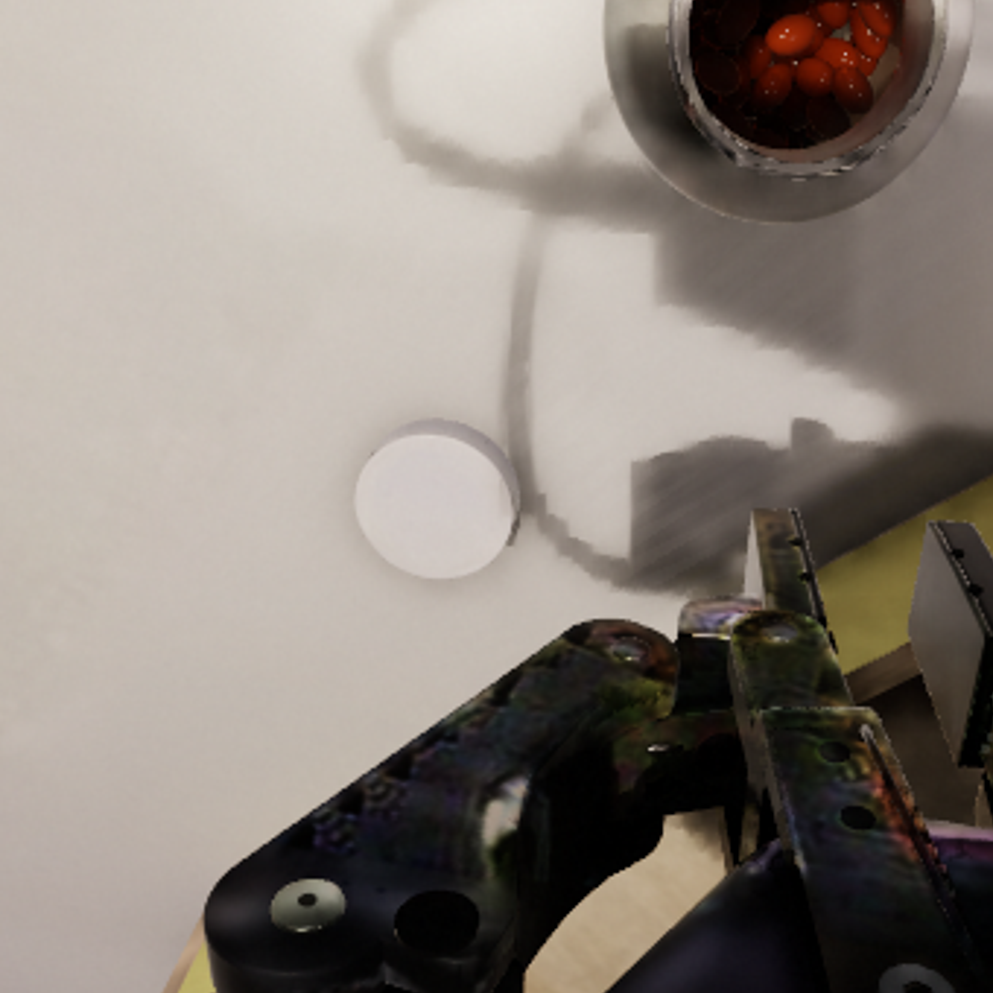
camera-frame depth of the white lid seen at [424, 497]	26 centimetres
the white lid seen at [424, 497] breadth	4 centimetres
